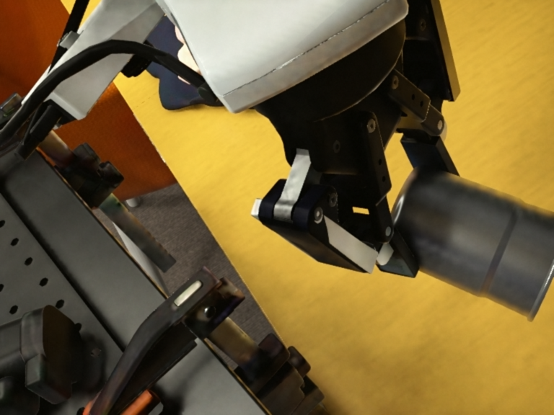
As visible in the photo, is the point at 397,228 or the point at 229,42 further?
the point at 397,228

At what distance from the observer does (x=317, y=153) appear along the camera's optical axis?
0.33 metres

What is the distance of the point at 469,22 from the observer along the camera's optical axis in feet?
2.46

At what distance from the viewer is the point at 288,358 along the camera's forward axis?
19.04 inches

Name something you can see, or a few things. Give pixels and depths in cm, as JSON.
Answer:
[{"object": "metallic cup", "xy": [490, 238], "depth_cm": 37.7}]

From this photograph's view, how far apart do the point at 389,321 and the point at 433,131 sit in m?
0.25

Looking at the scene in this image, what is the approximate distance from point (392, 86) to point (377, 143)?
0.087ft

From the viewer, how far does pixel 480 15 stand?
0.75 m

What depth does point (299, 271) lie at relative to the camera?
660 millimetres

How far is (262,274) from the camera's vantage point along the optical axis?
0.67 m

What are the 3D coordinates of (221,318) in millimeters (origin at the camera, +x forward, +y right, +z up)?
(425, -30, -60)

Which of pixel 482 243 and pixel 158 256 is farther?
pixel 158 256

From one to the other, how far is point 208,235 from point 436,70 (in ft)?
4.48

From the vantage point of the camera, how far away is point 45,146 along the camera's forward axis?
61.3 centimetres

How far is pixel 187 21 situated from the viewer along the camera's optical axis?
0.24 meters

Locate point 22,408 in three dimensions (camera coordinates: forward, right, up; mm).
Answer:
(424, -138, -109)

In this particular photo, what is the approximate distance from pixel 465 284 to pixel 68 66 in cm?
22.0

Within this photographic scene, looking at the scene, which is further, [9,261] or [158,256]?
[158,256]
